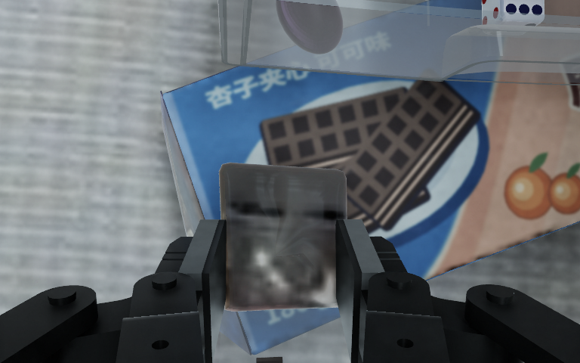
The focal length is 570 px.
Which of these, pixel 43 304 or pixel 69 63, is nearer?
pixel 43 304

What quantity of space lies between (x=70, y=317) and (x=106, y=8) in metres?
0.173

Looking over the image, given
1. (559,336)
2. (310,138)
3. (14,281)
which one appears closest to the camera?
(559,336)

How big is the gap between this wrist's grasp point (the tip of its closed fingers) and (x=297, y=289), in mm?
9

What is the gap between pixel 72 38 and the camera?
0.237m

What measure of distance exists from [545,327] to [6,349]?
3.53 inches

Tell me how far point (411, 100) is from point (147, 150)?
10.9cm

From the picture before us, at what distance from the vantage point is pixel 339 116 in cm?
20.1

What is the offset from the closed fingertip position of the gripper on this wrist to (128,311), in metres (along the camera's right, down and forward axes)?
(-0.030, 0.004, -0.041)

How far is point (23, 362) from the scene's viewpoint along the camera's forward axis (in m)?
0.092

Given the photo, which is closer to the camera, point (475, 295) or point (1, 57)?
point (475, 295)

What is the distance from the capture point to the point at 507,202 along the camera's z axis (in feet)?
0.672

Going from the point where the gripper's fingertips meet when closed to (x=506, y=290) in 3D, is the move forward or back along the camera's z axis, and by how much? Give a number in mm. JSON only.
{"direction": "back", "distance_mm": 45}

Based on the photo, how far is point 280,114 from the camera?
0.199m

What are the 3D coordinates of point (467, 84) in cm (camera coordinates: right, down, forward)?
(6.5, -3.5, 20.7)

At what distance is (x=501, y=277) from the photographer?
249mm

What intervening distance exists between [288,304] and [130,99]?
0.125 m

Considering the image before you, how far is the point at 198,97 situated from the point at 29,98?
84 millimetres

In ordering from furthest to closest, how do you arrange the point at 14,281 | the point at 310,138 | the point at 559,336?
the point at 14,281
the point at 310,138
the point at 559,336

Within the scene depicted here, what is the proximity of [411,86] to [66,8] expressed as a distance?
146 millimetres

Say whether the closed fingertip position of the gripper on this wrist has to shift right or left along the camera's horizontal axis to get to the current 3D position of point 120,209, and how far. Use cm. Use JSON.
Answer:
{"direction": "left", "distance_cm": 6.7}

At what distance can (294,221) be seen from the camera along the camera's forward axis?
6.14 inches

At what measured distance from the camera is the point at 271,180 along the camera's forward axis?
157 mm

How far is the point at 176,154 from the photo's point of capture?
0.656 ft

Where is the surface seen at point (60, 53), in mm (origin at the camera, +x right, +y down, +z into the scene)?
(-95, -53, 236)

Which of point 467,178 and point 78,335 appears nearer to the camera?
point 78,335

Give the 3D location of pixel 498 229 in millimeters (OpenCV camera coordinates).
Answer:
(75, 17, 204)
